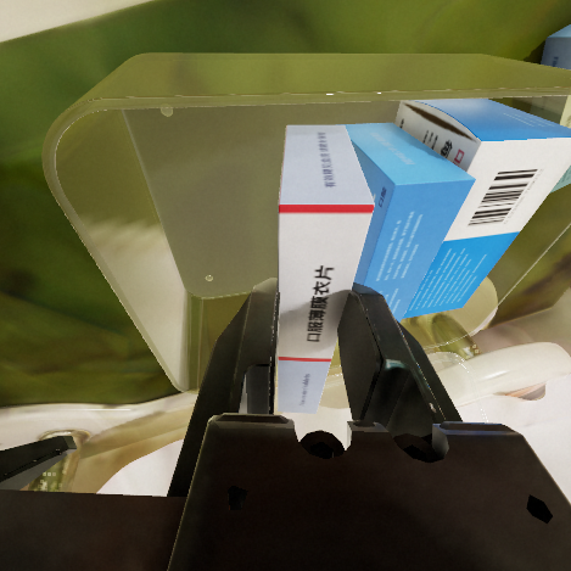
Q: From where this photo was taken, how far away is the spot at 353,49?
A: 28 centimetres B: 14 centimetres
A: B
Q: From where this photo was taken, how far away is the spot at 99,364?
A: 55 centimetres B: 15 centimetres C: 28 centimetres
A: C
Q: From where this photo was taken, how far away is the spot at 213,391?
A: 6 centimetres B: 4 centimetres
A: A
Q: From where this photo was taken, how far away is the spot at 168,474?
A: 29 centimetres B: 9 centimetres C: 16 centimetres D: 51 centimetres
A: A
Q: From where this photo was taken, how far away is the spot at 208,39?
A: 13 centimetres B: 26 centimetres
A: A
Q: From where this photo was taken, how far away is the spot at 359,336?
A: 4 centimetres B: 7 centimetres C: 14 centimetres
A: B
